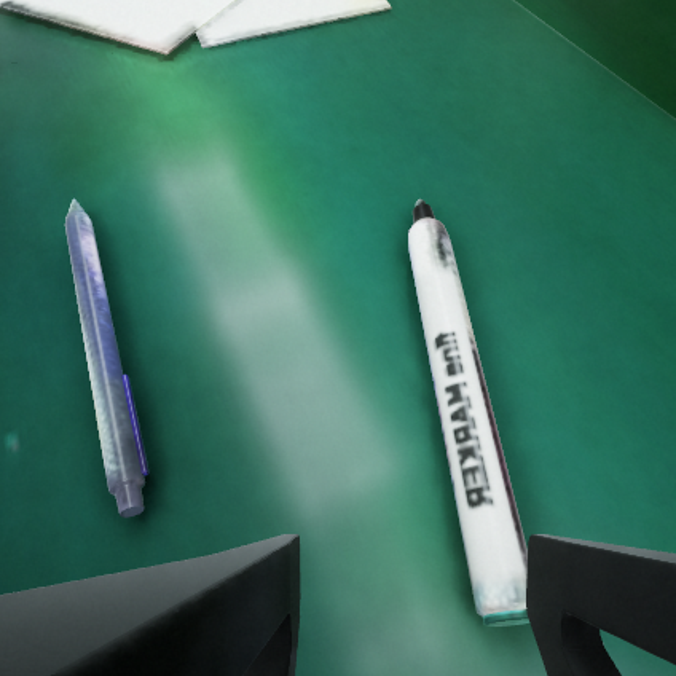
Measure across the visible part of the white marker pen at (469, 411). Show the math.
Real size ≈ 1.6 cm
Edge pixels: (440, 417), (492, 408)
Apparent size = √((492 - 440)² + (417 - 408)²) = 53 px
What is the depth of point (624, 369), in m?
0.188
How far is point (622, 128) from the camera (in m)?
0.264
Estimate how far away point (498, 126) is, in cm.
26.6
